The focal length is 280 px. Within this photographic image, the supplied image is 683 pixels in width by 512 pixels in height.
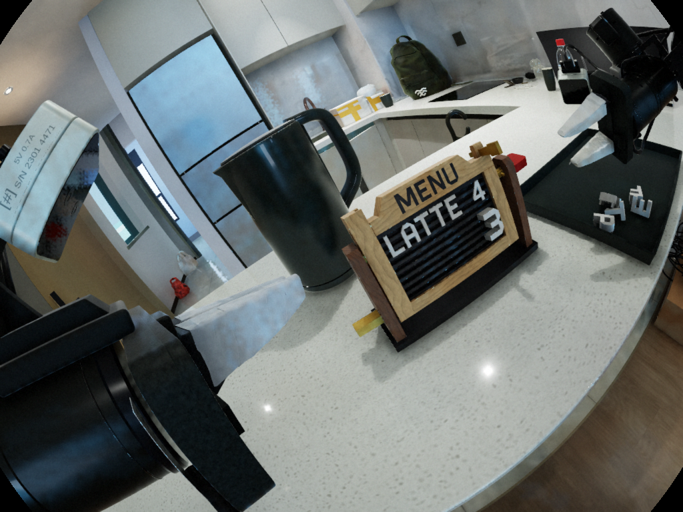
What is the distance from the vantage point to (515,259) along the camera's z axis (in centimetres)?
27.9

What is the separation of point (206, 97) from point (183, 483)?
5.800ft

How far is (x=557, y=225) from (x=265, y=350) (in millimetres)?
446

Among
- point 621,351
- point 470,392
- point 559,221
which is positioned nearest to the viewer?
point 470,392

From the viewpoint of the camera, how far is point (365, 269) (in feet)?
0.796

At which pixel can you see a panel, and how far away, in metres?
(441, 251), 0.263 metres

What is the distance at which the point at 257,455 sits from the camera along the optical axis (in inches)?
9.40

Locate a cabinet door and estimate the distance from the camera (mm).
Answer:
[403, 132], 1603 mm

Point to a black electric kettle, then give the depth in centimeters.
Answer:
[283, 209], 34.5 centimeters

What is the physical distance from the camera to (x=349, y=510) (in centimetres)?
16.2

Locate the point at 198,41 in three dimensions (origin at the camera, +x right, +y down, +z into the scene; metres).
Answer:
(-0.903, -1.353, 1.210)

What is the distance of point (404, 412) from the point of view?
0.221 meters

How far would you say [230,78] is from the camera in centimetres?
133.1

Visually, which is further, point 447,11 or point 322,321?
point 447,11

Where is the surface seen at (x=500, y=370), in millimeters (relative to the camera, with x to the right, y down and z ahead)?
(143, 103, 206)

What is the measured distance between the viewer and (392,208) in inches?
9.44

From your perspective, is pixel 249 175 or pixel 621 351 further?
pixel 621 351

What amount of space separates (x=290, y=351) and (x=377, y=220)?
0.718 ft

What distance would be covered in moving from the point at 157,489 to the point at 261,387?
9.38 inches

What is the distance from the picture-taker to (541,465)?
0.541 metres

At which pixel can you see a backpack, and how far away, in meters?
[418,81], 1.417 meters
